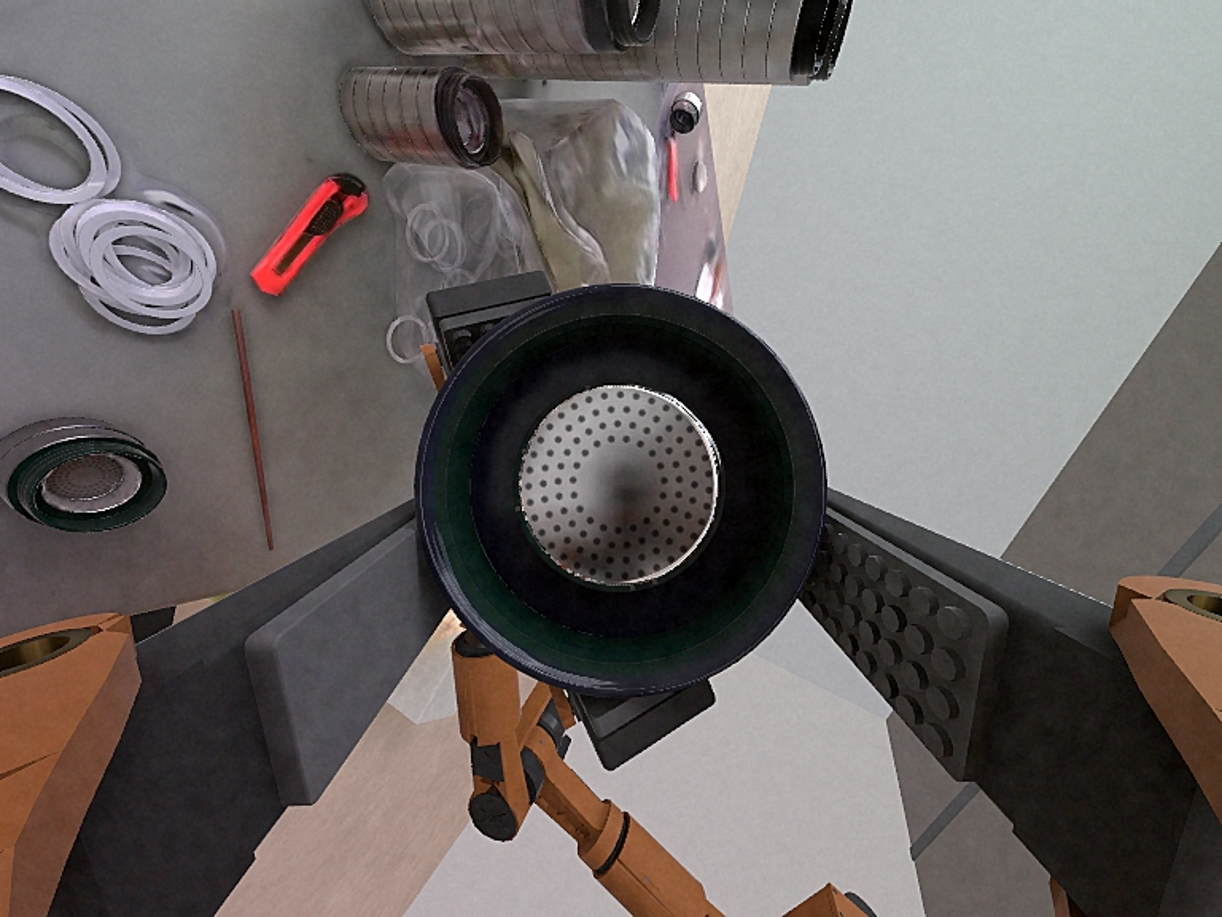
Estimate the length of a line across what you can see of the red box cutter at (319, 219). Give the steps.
Actual size ~ 13.3 cm
Edge pixels: (256, 284), (355, 183)
Size in pixels = sqrt((355 - 256)**2 + (284 - 183)**2) = 141 px
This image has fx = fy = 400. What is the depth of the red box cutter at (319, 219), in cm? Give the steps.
Depth = focal length * actual size / size in pixels = 400 * 13.3 / 141 = 37.7 cm
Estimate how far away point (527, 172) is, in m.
0.360
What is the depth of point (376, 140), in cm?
36.1
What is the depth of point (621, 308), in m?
0.070
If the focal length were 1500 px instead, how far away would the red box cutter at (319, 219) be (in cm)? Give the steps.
Depth = focal length * actual size / size in pixels = 1500 * 13.3 / 141 = 141.5 cm
